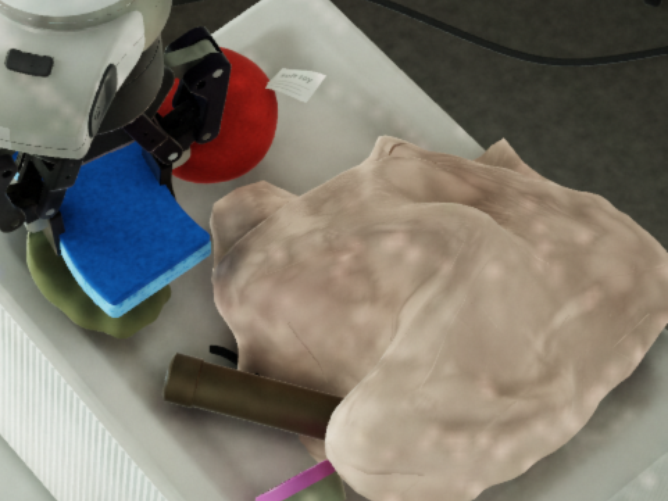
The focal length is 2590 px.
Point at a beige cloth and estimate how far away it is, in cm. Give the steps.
Position in the image: (508, 335)
Opposite edges: (337, 176), (565, 442)
Size in pixels = √((565 − 337)² + (442 − 176)²) = 350 px
Physical size ≈ 18.1 cm
Depth = focal length × physical size / size in pixels = 2590 × 18.1 / 350 = 133.9 cm
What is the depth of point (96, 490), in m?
1.401
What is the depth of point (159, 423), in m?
1.317
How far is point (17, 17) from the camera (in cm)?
112.7
